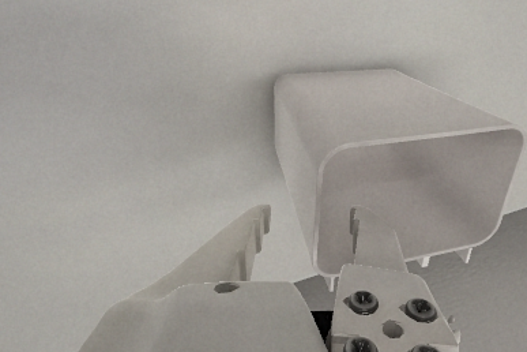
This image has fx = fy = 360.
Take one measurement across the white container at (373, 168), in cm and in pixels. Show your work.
True size ≈ 10.7 cm
Edge pixels: (287, 187), (526, 136)
Apparent size = sqrt((526 - 287)^2 + (187 - 136)^2) = 244 px
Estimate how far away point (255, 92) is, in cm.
21.5
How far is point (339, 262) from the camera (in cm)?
15.8
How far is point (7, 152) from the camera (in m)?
0.190
